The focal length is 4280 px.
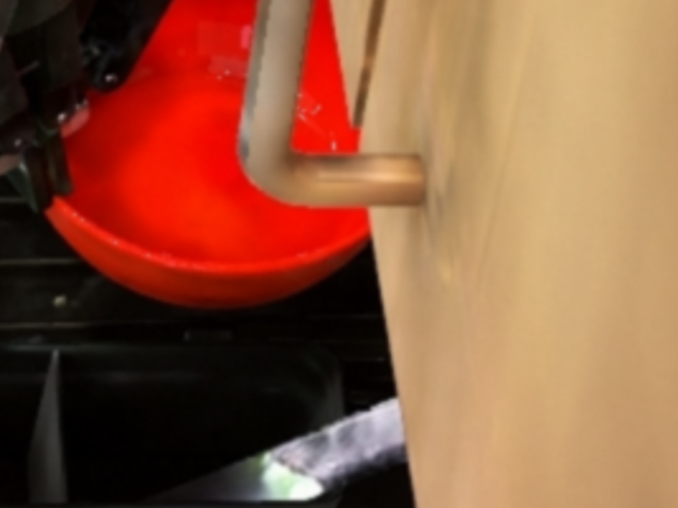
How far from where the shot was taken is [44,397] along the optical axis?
1333 mm

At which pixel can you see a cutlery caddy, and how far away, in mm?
[34, 435], 1364 mm

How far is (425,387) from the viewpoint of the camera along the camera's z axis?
0.818 metres

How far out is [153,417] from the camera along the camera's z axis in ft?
4.471

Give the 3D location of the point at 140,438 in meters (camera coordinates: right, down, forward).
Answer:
(-0.064, 0.059, 1.378)

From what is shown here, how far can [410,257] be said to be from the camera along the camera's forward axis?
0.831 meters

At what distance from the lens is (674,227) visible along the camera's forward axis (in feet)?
2.039

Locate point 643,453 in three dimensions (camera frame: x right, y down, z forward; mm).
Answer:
(46, 30, 643)

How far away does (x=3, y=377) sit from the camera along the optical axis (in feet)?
4.338

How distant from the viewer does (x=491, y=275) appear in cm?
75.3

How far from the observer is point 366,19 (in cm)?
86.8
